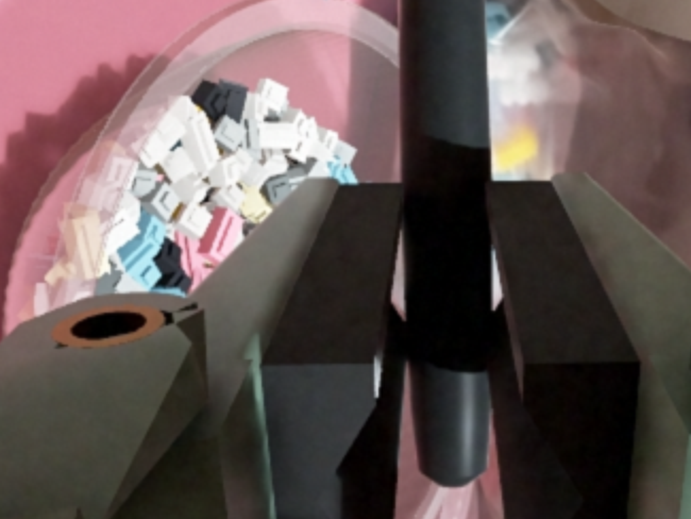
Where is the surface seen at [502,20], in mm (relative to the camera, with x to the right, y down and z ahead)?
(57, -85, 311)

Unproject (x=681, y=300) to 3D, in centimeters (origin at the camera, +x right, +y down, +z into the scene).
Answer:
(2.4, 0.3, 6.0)

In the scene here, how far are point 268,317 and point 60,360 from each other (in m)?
0.020

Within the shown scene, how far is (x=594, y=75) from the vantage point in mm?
315

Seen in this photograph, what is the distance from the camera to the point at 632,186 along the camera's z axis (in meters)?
0.331

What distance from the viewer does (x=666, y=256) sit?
7.0cm

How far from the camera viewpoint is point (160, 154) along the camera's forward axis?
0.209 m

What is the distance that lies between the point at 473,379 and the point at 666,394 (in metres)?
0.053

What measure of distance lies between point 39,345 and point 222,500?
13mm

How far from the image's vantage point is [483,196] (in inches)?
3.96

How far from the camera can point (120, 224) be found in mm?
196

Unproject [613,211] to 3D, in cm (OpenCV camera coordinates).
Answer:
(2.6, -0.5, 8.3)

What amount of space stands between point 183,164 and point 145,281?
0.030 m

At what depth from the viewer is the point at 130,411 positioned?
0.040m

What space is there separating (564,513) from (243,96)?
0.186 m

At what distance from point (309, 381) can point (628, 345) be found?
21mm

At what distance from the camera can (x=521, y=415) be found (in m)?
0.077

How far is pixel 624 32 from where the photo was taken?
1.053ft
